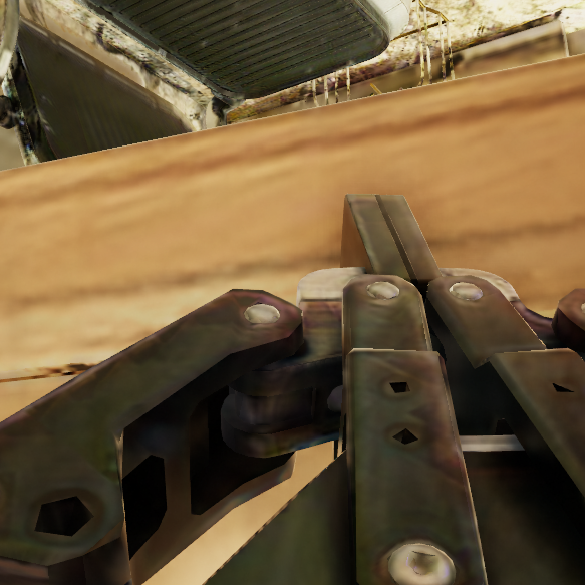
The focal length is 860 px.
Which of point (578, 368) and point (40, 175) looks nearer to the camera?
point (578, 368)

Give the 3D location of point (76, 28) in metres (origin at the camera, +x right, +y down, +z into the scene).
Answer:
(-0.251, -0.308, 1.005)

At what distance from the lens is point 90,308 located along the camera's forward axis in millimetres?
211

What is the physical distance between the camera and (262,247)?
0.645 ft

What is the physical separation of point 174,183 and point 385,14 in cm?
72.3

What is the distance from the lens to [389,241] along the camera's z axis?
0.146m

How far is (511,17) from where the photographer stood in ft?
3.370

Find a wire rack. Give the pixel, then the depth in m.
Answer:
[444,70], 0.988 m

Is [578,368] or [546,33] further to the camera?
[546,33]

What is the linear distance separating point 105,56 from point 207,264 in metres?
0.910

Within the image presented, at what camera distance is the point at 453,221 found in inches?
7.18

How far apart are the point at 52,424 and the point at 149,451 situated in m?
0.012

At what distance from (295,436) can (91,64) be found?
858mm

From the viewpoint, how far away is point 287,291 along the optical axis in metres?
0.195

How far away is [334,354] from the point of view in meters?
0.122

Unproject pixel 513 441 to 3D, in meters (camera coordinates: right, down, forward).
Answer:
(0.026, 0.018, 0.103)

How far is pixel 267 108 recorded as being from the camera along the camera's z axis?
1229mm

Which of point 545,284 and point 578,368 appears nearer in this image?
point 578,368
